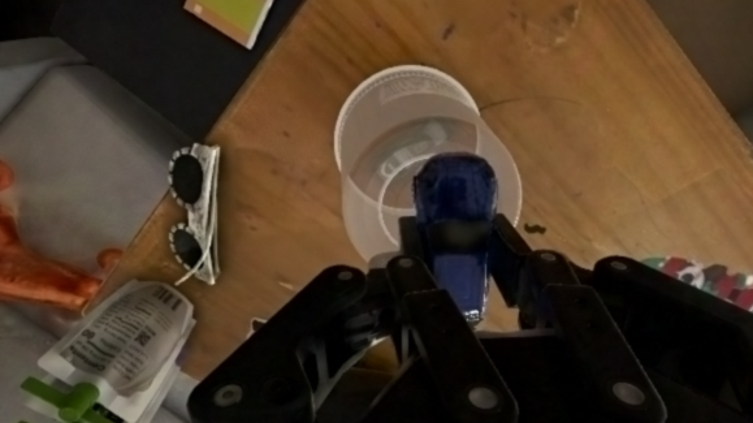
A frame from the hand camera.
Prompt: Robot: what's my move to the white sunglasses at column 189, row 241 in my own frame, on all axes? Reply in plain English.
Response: The displacement from the fingertips to the white sunglasses in the end-effector frame is 183mm to the left, 73mm down and 147mm forward.

